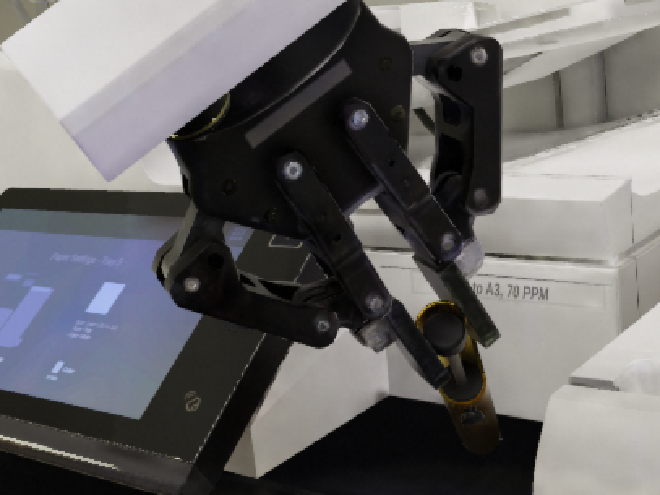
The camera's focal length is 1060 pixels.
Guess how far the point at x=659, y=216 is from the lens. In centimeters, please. 57.1 centimetres
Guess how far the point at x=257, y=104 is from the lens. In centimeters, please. 29.2 centimetres
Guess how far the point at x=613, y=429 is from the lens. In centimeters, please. 40.2 centimetres
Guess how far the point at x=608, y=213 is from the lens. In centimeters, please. 52.1 centimetres
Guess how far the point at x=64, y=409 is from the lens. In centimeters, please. 53.6 centimetres
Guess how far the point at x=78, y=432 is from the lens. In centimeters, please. 51.9 centimetres
